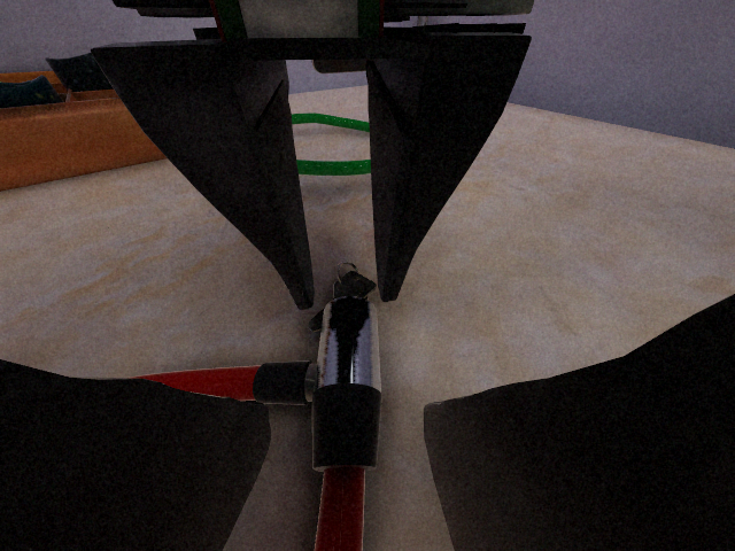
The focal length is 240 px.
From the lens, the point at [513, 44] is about 4.9 centimetres away.
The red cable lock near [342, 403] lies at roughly 7.6 centimetres from the camera.
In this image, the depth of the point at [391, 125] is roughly 7.0 centimetres.
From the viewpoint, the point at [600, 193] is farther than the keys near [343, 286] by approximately 10.7 centimetres.
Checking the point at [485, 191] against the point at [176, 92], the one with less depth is the point at [176, 92].
